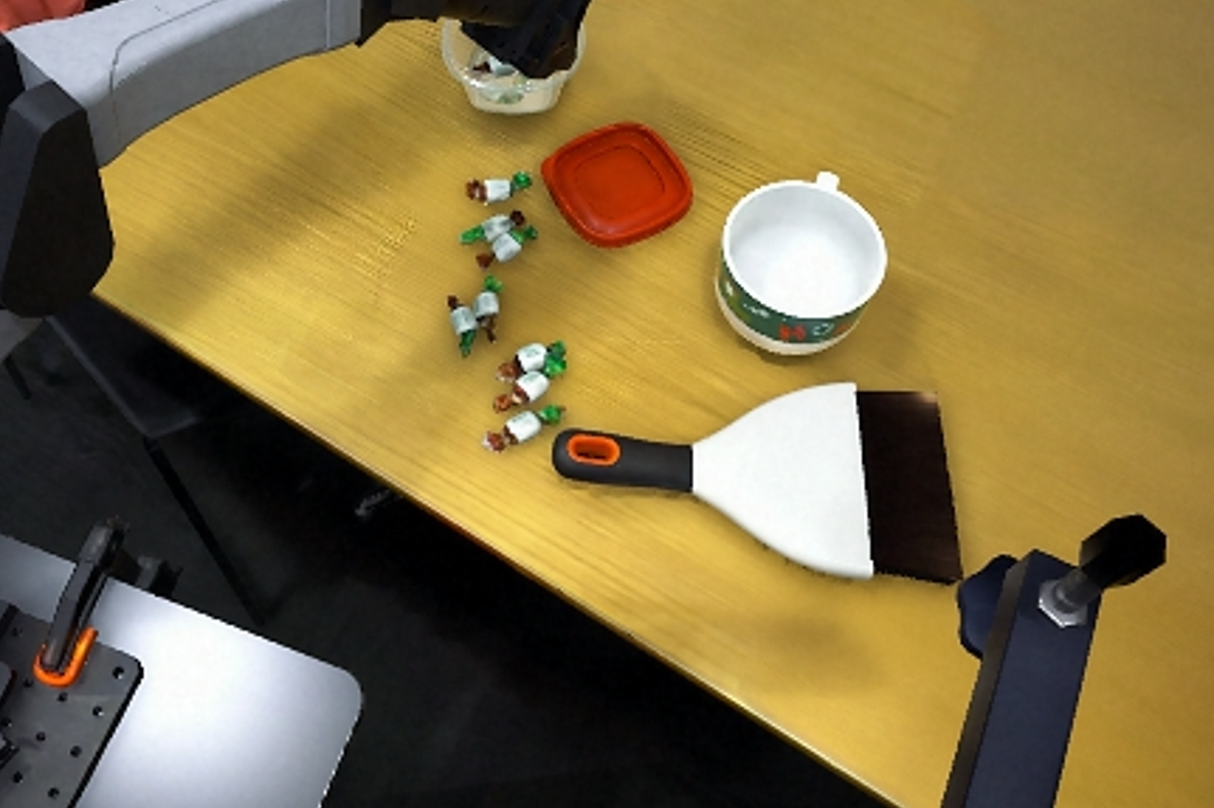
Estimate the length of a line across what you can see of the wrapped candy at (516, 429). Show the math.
Physical size ≈ 7.0 cm
Endpoints: (484, 446), (567, 405)
Apparent size = √((567 − 484)² + (446 − 405)²) = 93 px
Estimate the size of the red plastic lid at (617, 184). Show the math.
Physical size ≈ 11.4 cm
Endpoints: (560, 213), (675, 156)
Apparent size = √((675 − 560)² + (213 − 156)²) = 128 px
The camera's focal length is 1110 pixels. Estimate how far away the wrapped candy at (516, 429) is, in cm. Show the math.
Distance = focal length × physical size ÷ apparent size = 1110 × 7.0 ÷ 93 = 83.5 cm
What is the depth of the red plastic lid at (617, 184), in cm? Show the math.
Distance = focal length × physical size ÷ apparent size = 1110 × 11.4 ÷ 128 = 98.9 cm
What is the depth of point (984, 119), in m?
0.993
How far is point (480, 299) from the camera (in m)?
0.881
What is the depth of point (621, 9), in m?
1.065
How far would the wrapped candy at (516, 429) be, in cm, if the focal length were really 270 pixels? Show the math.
Distance = focal length × physical size ÷ apparent size = 270 × 7.0 ÷ 93 = 20.3 cm
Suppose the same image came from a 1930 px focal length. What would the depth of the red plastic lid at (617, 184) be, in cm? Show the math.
Distance = focal length × physical size ÷ apparent size = 1930 × 11.4 ÷ 128 = 171.9 cm
